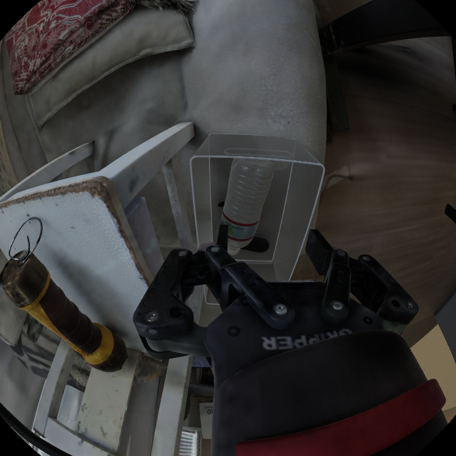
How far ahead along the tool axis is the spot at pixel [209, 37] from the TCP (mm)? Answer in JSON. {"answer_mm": 151}
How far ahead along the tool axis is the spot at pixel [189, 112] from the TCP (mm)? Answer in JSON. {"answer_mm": 212}
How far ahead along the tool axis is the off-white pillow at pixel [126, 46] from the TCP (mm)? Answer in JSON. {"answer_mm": 135}
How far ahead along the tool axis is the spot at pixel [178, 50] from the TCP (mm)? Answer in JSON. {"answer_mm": 185}
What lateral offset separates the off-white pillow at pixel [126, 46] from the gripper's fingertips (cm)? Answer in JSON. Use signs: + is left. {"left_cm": 19.0}
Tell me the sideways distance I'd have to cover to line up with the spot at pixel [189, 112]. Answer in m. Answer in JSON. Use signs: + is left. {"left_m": 0.104}
